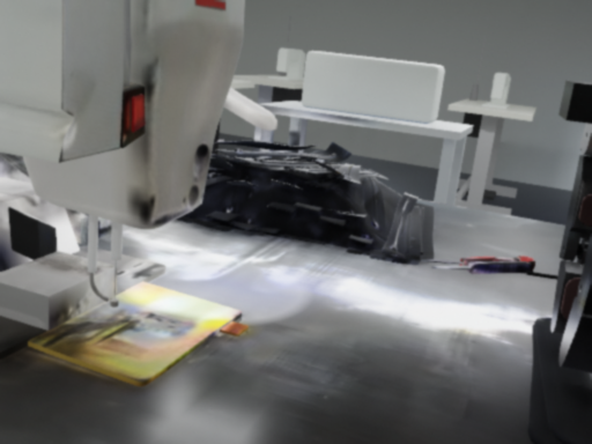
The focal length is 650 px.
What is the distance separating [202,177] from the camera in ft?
1.366

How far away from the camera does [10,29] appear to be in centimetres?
28.0

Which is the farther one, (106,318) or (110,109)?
(106,318)

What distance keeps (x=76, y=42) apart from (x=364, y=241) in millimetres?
430

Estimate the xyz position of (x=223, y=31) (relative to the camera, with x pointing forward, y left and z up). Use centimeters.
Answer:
(38.2, 4.2, 11.1)

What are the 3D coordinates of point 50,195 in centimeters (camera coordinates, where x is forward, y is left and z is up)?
(38.6, 14.5, 1.5)

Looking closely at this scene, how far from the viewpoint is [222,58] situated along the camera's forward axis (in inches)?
15.43

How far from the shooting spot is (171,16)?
33.3 cm

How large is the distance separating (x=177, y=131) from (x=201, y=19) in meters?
0.062

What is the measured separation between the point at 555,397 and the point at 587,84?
0.190m

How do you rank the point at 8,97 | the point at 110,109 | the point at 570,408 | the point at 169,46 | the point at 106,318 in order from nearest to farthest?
the point at 8,97
the point at 110,109
the point at 169,46
the point at 570,408
the point at 106,318

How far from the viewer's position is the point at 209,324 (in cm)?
45.4

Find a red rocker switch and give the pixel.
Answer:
(137, 102)

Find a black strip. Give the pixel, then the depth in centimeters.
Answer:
(399,228), 73.0 centimeters

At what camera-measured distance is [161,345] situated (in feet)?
1.365

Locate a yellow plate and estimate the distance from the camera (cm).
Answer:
(117, 345), 41.0 cm

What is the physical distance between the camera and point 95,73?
0.975 feet

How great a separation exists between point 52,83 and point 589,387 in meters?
0.365

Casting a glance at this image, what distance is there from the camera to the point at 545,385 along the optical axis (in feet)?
1.365

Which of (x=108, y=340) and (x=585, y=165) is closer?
(x=108, y=340)
